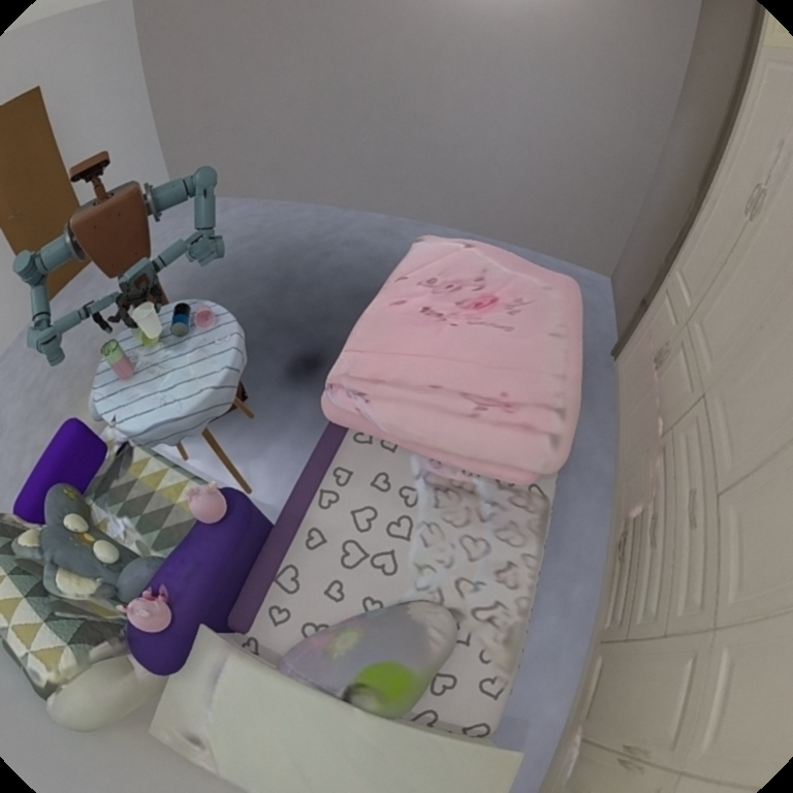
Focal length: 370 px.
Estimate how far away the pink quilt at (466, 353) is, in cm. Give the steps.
True size ≈ 89.0 cm
Edges: (361, 315), (581, 395)
Size in the image = sqrt((581 - 361)^2 + (395 - 315)^2) = 234 px
Depth = focal length * true size / size in the image = 370 * 89.0 / 234 = 140.7 cm
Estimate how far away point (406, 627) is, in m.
0.92
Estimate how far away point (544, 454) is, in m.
1.13
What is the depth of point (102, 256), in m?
0.97
